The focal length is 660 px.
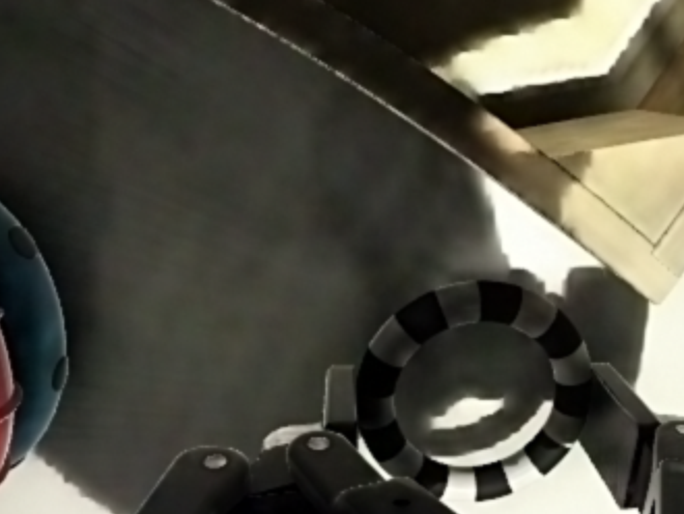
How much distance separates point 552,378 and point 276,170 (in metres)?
0.10

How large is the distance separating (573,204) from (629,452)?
57mm

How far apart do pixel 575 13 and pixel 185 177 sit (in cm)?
10.7

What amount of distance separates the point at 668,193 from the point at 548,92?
5.4 cm

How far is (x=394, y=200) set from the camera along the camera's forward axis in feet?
0.55

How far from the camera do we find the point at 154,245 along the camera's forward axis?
171mm

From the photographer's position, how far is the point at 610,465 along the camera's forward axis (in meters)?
0.14

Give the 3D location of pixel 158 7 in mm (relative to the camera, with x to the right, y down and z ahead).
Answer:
(-45, -64, 155)

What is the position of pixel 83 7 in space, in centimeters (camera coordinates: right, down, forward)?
(-6.5, -6.7, 15.5)

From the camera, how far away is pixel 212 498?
3.99 inches

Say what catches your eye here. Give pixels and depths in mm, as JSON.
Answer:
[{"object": "striped ring", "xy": [452, 311], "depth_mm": 149}]

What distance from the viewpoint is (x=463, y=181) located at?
6.53 inches

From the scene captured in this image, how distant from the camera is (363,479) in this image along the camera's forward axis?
105 millimetres

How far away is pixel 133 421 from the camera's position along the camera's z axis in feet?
0.61

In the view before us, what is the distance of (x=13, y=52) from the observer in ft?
0.52
